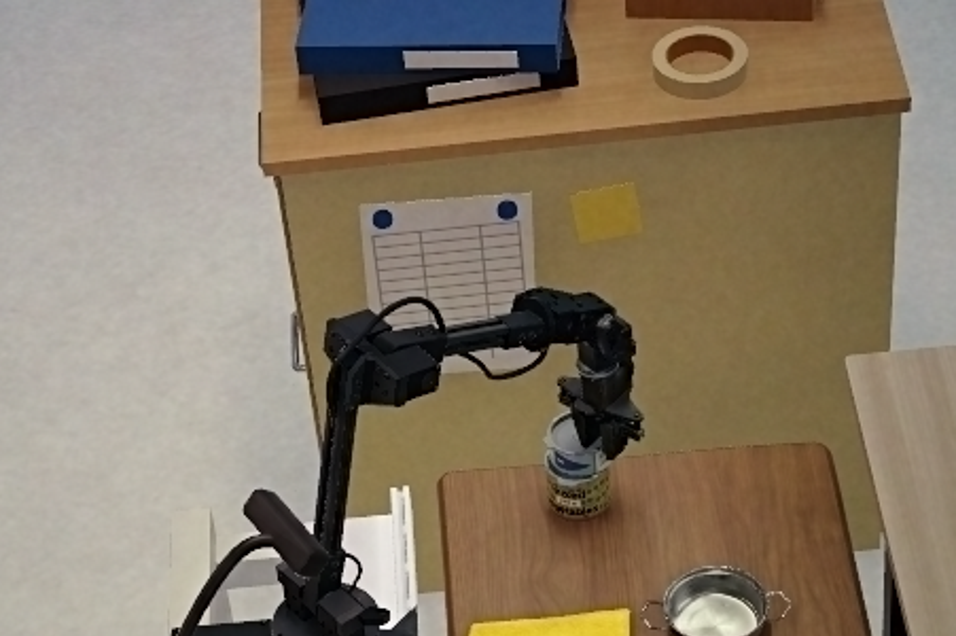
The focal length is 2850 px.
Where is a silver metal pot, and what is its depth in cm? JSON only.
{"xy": [713, 620], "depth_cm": 269.5}
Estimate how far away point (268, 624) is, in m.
2.674
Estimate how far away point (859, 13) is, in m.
3.348
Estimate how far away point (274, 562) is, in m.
2.867
